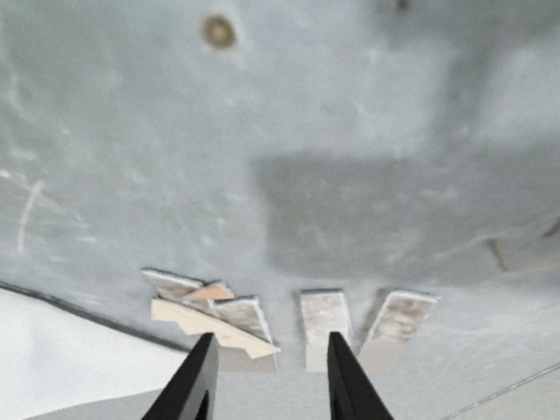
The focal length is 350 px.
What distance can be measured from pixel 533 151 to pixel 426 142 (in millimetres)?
32

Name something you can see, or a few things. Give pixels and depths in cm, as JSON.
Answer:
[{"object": "tan zigzag scrap", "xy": [163, 309], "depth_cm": 19.3}, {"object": "small orange triangle scrap", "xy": [223, 293], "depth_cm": 18.0}, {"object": "mottled leather strip", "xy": [410, 306], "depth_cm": 17.2}]

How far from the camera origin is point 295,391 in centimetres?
29.8

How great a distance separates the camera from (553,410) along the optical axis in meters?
0.272

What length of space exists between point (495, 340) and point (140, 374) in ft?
0.736

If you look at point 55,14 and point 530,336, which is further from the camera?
point 530,336

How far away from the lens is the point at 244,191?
128mm

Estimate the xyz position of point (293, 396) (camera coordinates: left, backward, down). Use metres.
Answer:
(-0.012, -0.309, 0.165)

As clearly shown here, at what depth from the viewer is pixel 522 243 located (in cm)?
13.4

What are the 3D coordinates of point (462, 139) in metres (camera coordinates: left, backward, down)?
(-0.054, -0.103, -0.021)

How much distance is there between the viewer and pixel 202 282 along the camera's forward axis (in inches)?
7.05

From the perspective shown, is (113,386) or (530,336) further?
(113,386)

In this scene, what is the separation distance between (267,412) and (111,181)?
12.58 inches

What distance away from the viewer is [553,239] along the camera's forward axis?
0.430 ft

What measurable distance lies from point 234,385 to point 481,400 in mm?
199

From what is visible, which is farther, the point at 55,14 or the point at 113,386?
the point at 113,386

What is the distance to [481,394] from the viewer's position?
261 mm

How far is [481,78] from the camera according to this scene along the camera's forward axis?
8.9cm
